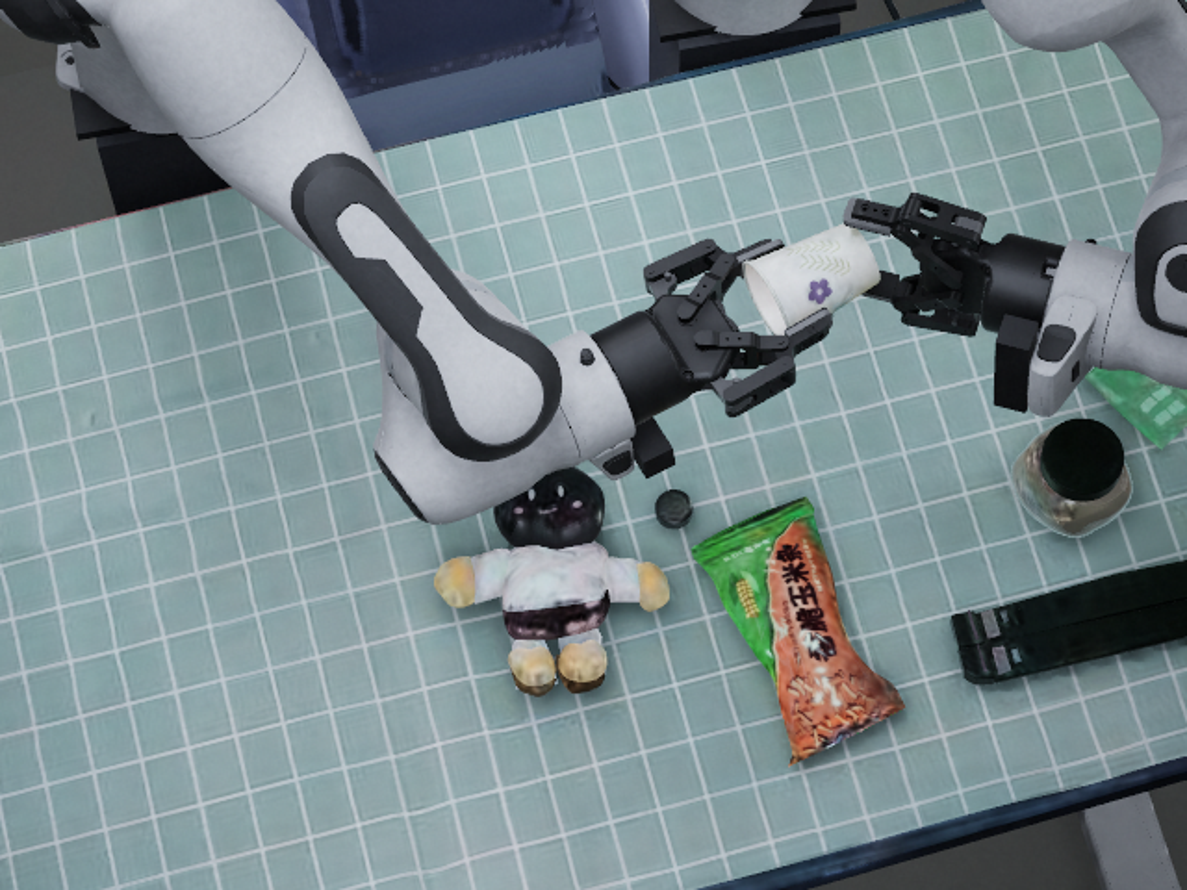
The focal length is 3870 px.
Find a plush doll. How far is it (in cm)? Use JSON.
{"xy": [562, 581], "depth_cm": 304.9}
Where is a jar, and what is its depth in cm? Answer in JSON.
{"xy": [1072, 523], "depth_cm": 306.4}
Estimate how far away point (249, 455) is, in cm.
315.2
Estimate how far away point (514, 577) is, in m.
3.06
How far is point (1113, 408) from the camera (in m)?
3.16
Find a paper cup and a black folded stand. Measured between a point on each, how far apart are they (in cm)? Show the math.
Paper cup: pixel (785, 292), depth ≈ 284.4 cm
Black folded stand: pixel (1106, 623), depth ≈ 307.0 cm
Offset across the image ≈ 36.8 cm
Depth offset = 307.0 - 284.4 = 22.6 cm
Distance = √(offset across the image² + depth offset²) = √(36.8² + 22.6²) = 43.2 cm
